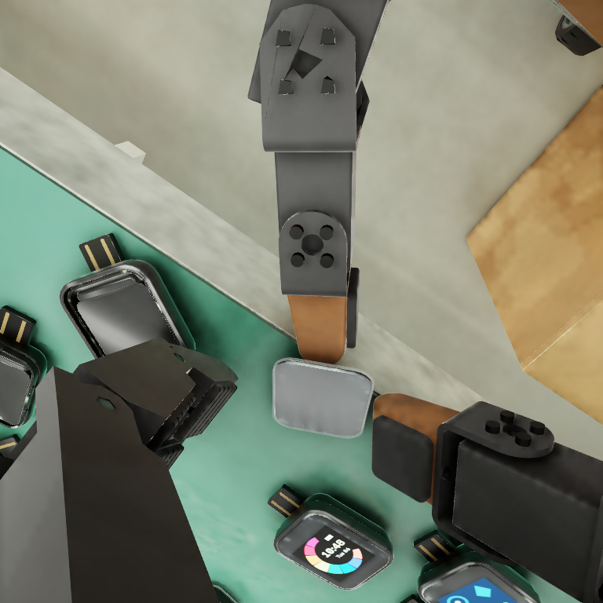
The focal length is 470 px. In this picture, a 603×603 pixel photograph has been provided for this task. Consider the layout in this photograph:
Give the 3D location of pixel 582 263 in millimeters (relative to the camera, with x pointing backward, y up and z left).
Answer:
(-533, 43, -315)

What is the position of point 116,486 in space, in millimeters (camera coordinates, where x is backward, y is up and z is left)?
(-67, -26, 26)

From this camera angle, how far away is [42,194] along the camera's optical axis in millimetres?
159

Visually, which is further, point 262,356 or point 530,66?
point 530,66

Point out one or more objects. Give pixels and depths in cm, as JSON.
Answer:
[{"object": "grey cover", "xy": [341, 406], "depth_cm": 16.8}, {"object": "smartwatch", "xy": [357, 544], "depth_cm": 19.2}]

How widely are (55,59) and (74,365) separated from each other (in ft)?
2.978

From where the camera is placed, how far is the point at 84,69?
2.872ft

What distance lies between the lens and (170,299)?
163 millimetres

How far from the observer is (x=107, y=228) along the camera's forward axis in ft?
0.527

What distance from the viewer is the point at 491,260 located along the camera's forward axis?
0.743 metres

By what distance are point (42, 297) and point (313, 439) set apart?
0.117m

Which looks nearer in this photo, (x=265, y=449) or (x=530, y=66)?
(x=265, y=449)

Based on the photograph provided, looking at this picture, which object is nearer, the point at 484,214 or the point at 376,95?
the point at 376,95

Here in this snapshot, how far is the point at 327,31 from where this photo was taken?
0.339 ft

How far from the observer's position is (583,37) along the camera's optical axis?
61.5cm

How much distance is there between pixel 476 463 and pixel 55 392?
0.345 ft

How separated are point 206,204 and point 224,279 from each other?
0.823 m

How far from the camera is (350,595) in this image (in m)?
0.228
